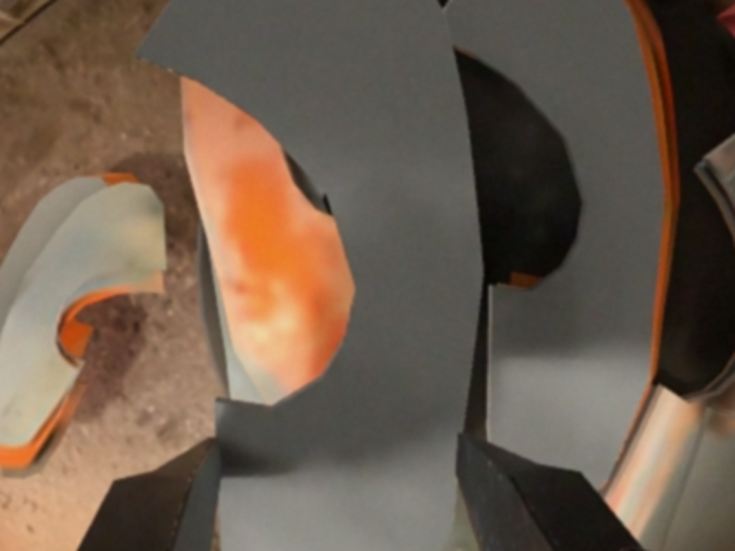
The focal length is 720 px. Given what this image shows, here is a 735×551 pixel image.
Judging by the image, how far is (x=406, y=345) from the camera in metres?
0.13

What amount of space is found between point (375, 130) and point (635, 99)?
0.09 meters

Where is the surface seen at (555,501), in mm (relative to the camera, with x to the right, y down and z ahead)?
(26, 30, 91)

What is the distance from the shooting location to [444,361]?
12.9 cm

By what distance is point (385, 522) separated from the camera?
13.3 cm

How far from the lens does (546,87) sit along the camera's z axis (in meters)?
0.17

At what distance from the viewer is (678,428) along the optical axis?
190 millimetres

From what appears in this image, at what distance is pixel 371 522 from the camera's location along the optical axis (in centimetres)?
13.3

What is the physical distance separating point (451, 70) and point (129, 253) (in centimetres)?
24.6

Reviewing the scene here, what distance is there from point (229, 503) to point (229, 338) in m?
0.06

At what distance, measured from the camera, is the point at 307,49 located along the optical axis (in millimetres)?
119

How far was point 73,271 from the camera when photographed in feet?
1.08

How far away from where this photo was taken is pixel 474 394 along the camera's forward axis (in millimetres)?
196

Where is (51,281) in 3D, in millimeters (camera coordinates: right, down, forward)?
(-154, -1, 328)

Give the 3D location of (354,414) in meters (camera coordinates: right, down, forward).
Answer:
(-0.002, 0.025, 0.129)
